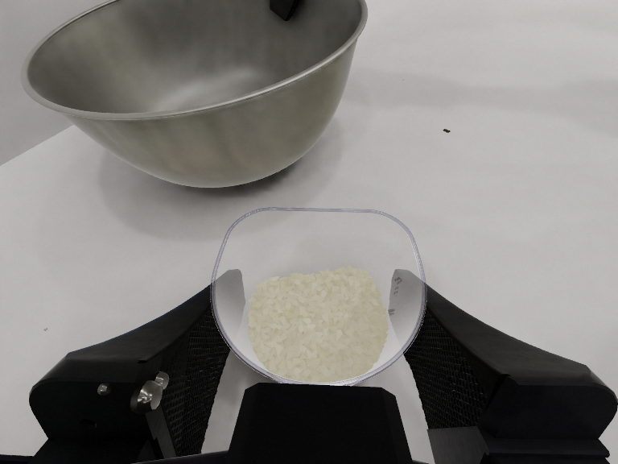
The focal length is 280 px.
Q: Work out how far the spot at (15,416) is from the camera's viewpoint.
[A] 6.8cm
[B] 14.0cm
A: [B] 14.0cm
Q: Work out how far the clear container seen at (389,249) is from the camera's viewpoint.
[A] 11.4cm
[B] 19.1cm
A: [A] 11.4cm
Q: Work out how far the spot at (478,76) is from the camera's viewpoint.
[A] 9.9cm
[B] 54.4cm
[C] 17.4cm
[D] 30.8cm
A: [D] 30.8cm
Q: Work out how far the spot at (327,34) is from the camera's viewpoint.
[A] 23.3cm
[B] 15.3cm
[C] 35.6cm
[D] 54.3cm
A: [A] 23.3cm
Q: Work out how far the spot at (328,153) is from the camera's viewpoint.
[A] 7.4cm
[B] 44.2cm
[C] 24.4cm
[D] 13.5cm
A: [C] 24.4cm
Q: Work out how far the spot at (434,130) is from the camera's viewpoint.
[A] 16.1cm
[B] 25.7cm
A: [B] 25.7cm
